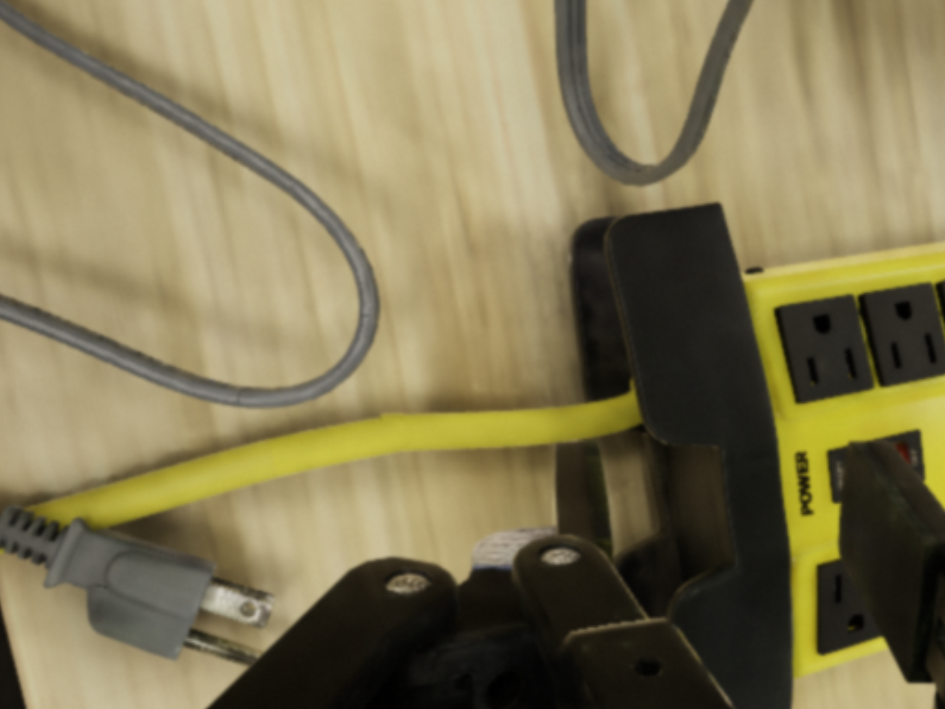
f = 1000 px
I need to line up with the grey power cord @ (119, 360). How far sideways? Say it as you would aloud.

left one hundred twenty millimetres

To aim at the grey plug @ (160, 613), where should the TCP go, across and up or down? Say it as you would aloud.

left one hundred twenty-one millimetres, down fifty-eight millimetres

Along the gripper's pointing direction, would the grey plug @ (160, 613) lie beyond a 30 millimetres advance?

yep

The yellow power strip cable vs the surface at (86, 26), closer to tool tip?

the yellow power strip cable

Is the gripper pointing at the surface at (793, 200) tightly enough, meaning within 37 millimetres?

nope

